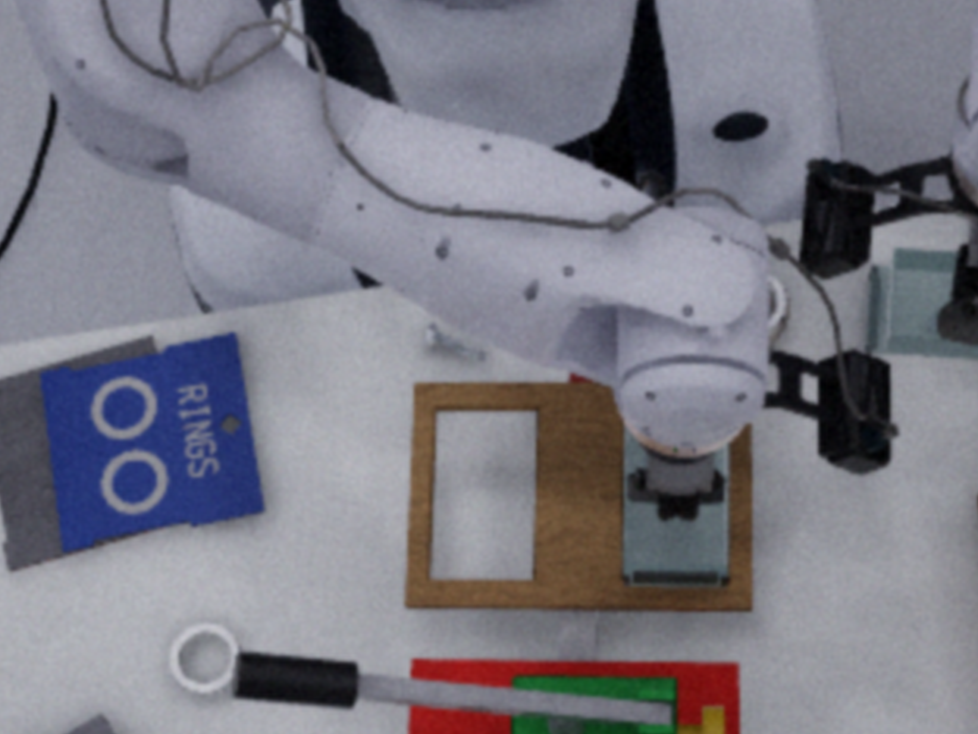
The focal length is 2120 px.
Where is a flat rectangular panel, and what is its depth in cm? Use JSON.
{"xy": [139, 437], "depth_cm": 147.5}
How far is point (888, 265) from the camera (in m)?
1.46
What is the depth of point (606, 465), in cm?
135.7
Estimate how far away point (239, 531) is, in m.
1.45
